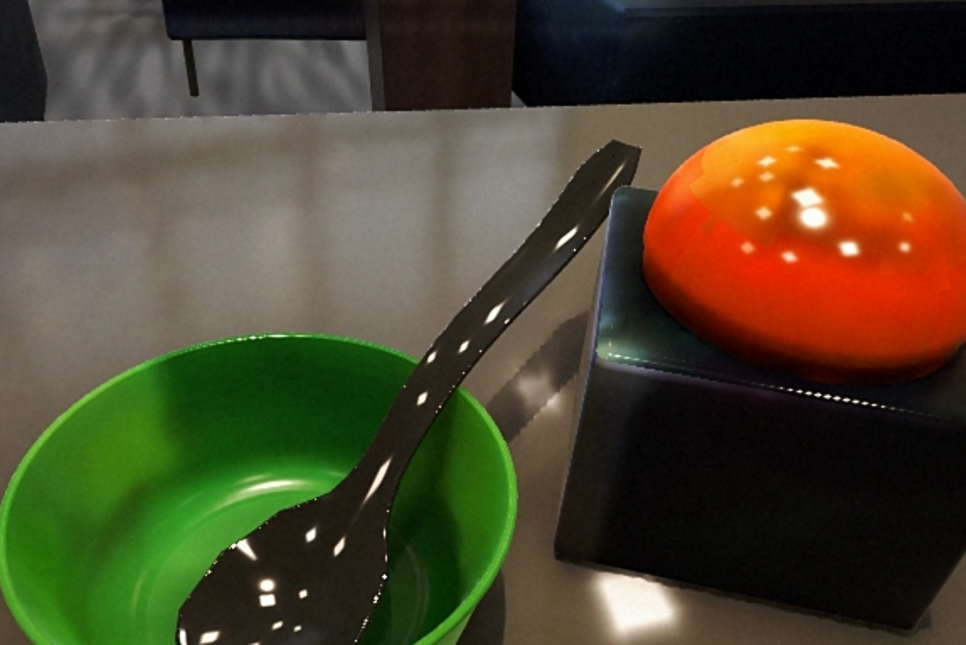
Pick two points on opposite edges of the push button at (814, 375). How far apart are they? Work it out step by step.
Physical span ≈ 12.8 cm
Opposite edges: (769, 600), (864, 128)
Apparent span = √((864 - 769)² + (600 - 128)²) = 481 px
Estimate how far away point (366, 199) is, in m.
0.41
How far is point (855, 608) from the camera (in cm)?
22.9
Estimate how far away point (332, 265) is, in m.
0.36
